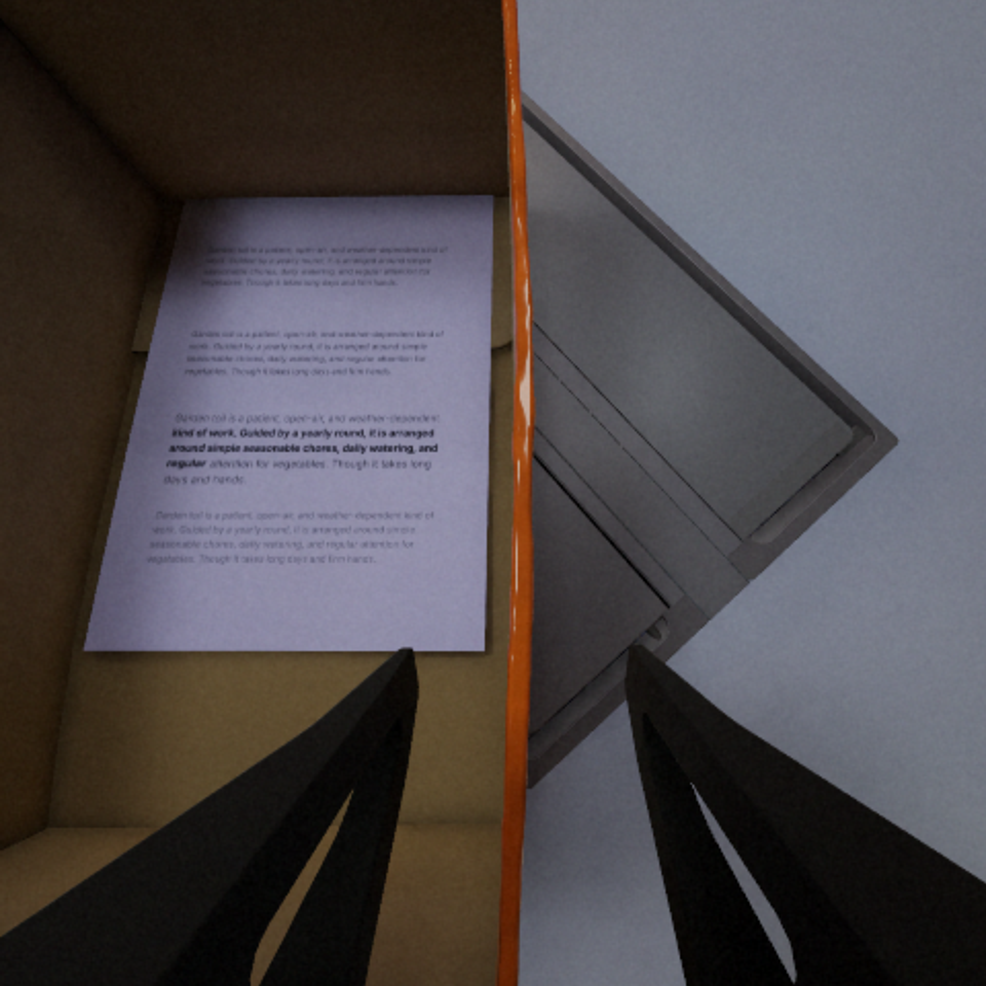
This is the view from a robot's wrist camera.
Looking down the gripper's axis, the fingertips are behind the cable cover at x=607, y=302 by 25.0 centimetres.
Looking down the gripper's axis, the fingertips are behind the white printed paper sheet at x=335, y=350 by 21.1 centimetres.
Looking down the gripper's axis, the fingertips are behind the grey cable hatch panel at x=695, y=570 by 13.9 centimetres.
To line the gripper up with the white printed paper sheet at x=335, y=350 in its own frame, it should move 11.3 centimetres left and 5.2 centimetres up.
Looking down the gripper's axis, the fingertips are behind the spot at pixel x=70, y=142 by 22.6 centimetres.
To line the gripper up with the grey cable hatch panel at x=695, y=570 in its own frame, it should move 10.3 centimetres right and 6.4 centimetres down.
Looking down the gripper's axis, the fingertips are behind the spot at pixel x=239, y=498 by 15.2 centimetres.
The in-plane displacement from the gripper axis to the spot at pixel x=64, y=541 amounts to 24.2 centimetres left and 3.6 centimetres down.
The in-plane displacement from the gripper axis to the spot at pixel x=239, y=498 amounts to 15.9 centimetres left and 2.2 centimetres down.
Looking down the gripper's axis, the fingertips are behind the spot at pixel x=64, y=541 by 12.8 centimetres.
